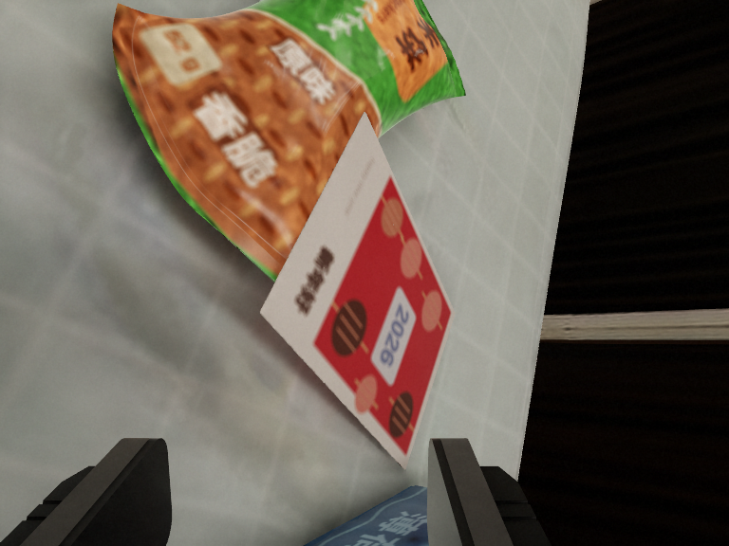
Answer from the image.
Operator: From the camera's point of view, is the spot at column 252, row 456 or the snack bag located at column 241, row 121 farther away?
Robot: The spot at column 252, row 456 is more distant.
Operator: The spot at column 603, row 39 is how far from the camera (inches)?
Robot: Roughly 31.2 in.
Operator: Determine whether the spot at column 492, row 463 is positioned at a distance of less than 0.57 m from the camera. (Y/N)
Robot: Y
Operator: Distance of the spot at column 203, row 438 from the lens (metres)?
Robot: Approximately 0.186 m.
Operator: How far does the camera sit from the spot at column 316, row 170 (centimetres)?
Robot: It's roughly 17.8 cm from the lens.
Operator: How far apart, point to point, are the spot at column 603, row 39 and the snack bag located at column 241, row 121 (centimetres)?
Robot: Roughly 79.7 cm in a straight line.
